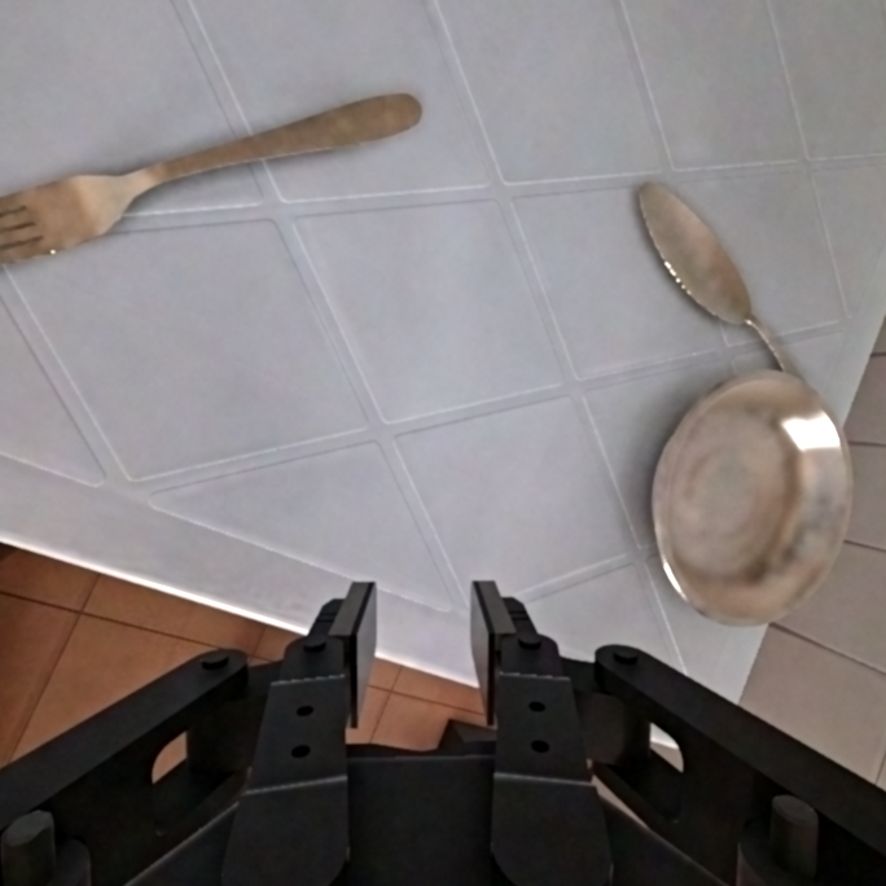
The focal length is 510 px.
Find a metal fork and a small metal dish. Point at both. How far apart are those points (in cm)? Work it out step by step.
Metal fork: pixel (47, 205), depth: about 20.1 cm
Small metal dish: pixel (732, 483), depth: about 32.7 cm
Offset across the image: about 36.2 cm
Depth offset = 32.7 - 20.1 = 12.6 cm
Straight-line distance = sqrt(offset across the image^2 + depth offset^2) = sqrt(36.2^2 + 12.6^2) = 38.3 cm
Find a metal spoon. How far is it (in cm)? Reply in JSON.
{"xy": [674, 228], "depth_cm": 30.0}
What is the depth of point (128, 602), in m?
0.893
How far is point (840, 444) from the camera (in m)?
0.318
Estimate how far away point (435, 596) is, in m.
0.267
